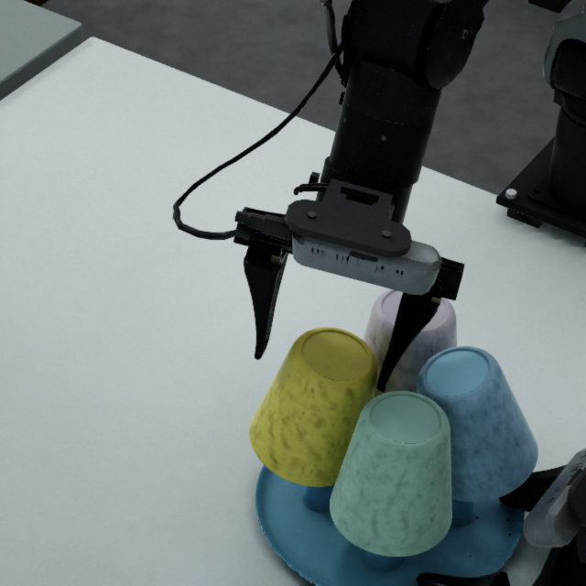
camera depth of the surface at (x=124, y=404): 1.32 m.
sensor-to-green cup at (x=413, y=494) distance: 1.12 m.
which farther the surface at (x=585, y=375) or the surface at (x=284, y=435): The surface at (x=585, y=375).
